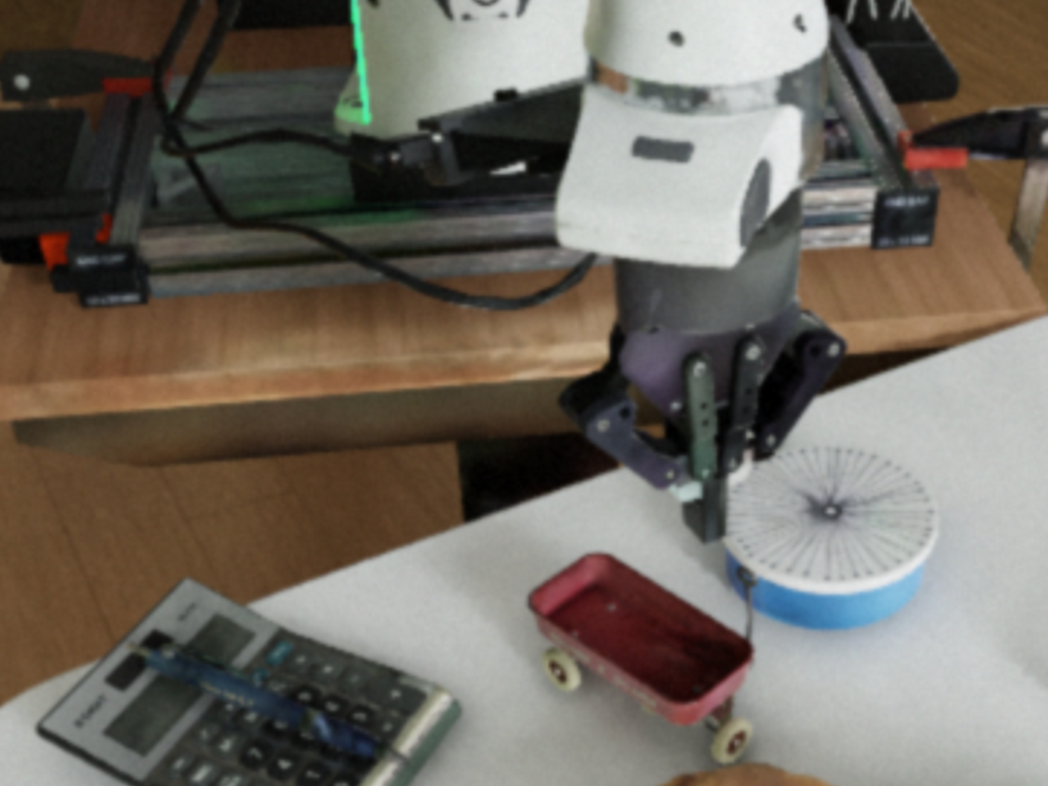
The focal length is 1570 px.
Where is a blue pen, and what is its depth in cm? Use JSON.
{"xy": [349, 738], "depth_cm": 65.2}
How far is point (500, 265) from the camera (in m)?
0.93
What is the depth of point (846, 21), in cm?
110.0
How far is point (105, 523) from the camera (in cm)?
191.7
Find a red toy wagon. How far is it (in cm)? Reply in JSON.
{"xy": [683, 671], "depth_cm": 67.7}
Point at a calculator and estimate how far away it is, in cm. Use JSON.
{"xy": [259, 781], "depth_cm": 64.6}
